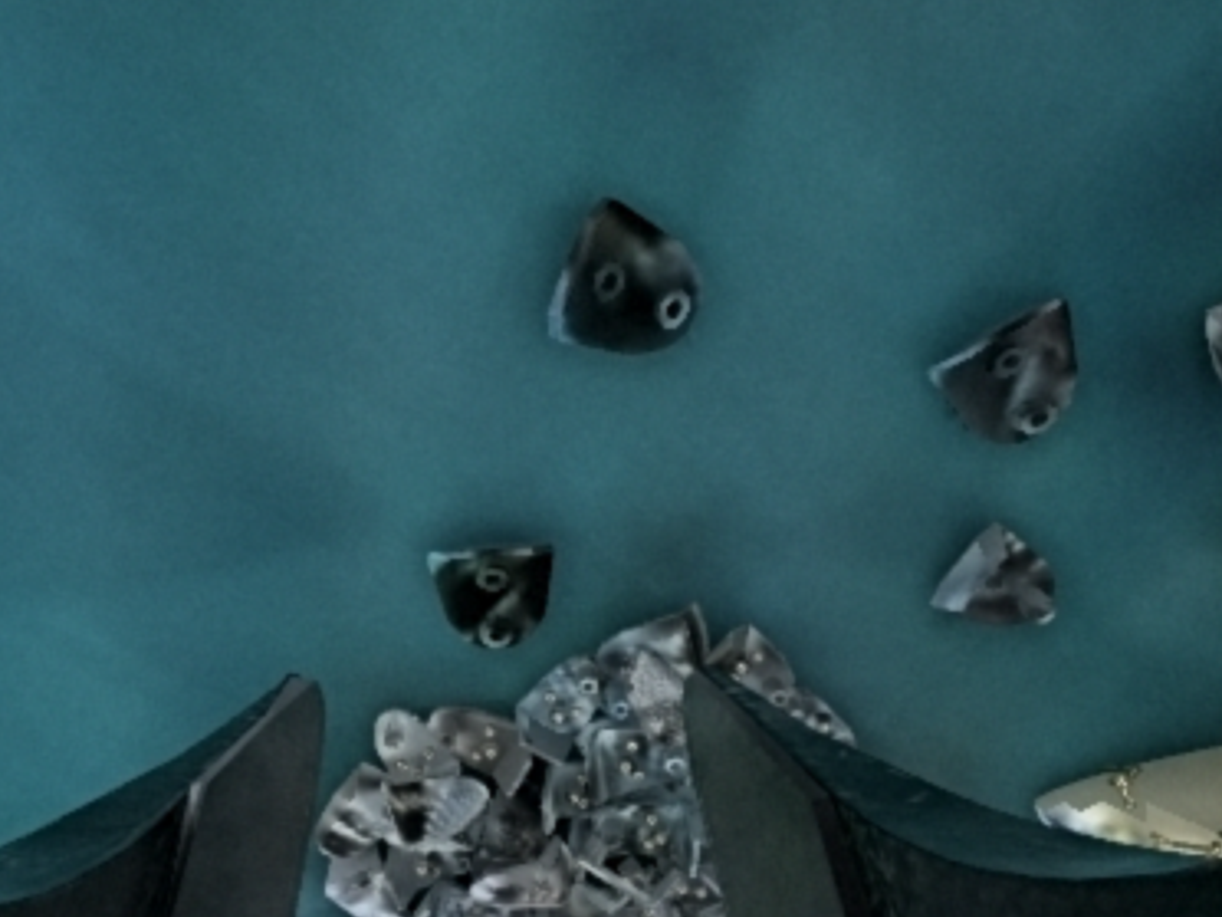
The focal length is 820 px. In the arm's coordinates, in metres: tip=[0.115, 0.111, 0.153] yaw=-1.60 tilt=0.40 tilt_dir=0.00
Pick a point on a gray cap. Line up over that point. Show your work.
Gray cap: pixel (353, 879)
Spot straight below the gripper: (496, 531)
Gap right in the image ≈ -0.041 m
Gap up in the image ≈ -0.099 m
Image right, in the arm's axes = (cos(yaw), sin(yaw)) = (cos(-1.60), sin(-1.60)) = (-0.029, -1.000)
Image up, in the arm's axes = (-sin(yaw), cos(yaw)) = (1.000, -0.029)
Move = gap right * image right + gap up * image up = -0.041 * (-0.029, -1.000) + (-0.099) * (1.000, -0.029) = (-0.098, 0.044) m
Target = tip + move = (0.115, 0.111) + (-0.098, 0.044) = (0.017, 0.155) m
Distance to move = sqrt((-0.098)^2 + 0.044^2) = 0.107 m
Lined up already (within 0.02 m)? 0.107 >= 0.02, so no
